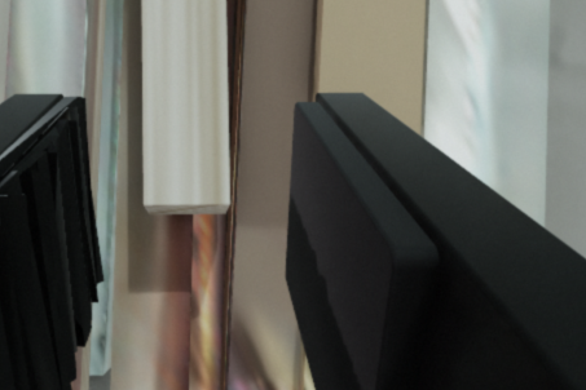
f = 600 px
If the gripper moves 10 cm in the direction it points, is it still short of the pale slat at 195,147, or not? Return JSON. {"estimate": false}
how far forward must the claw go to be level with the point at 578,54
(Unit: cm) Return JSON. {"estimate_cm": 15.9}
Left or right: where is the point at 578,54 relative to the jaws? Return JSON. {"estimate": "right"}
